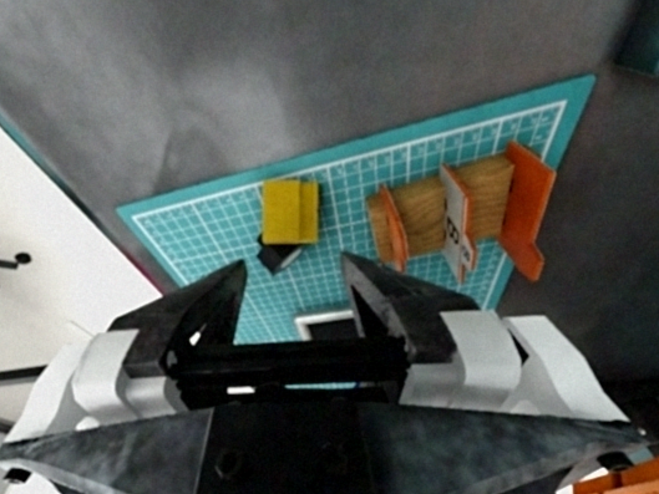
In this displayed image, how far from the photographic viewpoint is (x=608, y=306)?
1.106ft

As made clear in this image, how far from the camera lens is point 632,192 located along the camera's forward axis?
24.2cm

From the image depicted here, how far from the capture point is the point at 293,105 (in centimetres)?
17.0

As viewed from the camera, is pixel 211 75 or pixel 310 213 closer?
pixel 211 75

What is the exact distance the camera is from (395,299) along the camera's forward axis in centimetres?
8.8

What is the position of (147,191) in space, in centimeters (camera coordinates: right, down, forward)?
(-13.4, -3.9, 18.7)

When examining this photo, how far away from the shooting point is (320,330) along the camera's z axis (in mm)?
300

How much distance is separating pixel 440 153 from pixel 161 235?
0.684 ft

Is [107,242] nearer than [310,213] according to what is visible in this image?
No

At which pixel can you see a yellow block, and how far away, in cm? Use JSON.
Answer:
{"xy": [283, 199], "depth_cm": 18.5}

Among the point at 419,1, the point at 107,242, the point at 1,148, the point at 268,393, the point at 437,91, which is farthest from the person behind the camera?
the point at 107,242

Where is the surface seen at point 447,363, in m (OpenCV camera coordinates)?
(0.029, 0.032, 0.076)

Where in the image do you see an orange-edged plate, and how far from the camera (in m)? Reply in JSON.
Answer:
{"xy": [531, 209], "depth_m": 0.184}

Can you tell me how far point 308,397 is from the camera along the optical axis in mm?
64

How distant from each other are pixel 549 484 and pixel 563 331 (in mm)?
373

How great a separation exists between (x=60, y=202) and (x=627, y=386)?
156.1 centimetres

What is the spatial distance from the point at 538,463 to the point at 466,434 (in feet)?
0.043

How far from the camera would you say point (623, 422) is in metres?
0.069

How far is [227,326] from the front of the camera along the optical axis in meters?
0.119
